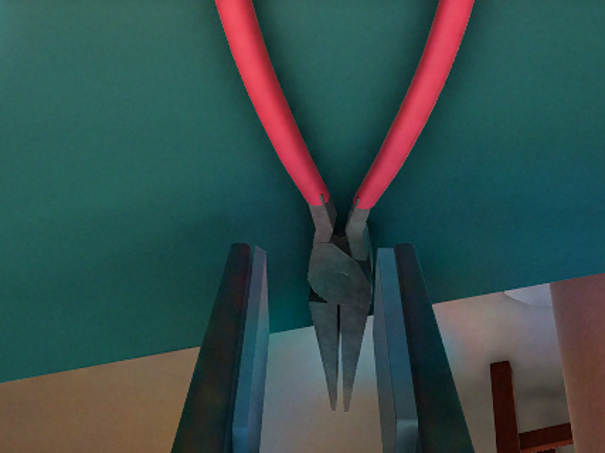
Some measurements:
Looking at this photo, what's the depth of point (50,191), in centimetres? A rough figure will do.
16
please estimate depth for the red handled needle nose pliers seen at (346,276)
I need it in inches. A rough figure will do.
6
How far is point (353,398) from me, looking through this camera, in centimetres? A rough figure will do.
121
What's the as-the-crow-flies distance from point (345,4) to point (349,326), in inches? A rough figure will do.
3
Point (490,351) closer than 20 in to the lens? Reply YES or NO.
NO
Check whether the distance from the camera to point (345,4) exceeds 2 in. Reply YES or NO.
YES
